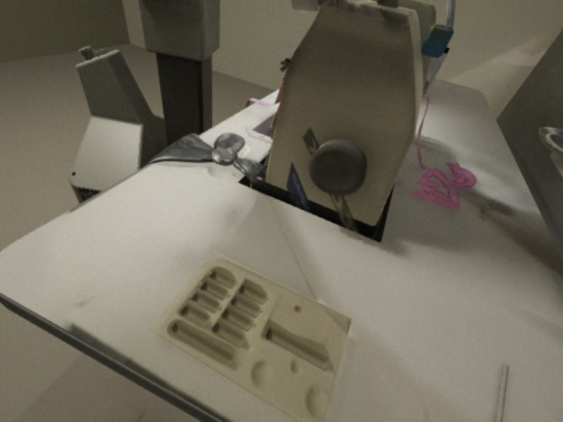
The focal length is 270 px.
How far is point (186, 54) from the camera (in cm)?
68.4
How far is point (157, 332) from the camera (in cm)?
21.6
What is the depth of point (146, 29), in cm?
65.6
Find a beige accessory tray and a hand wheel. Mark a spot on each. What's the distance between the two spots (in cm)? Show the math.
Beige accessory tray: pixel (258, 325), depth ≈ 23.2 cm
Hand wheel: pixel (335, 177), depth ≈ 29.4 cm
Gap in the image plane ≈ 15.7 cm
Depth gap = 29.4 - 23.2 = 6.2 cm
Distance = √(gap in the image plane² + depth gap²) = √(15.7² + 6.2²) = 16.9 cm
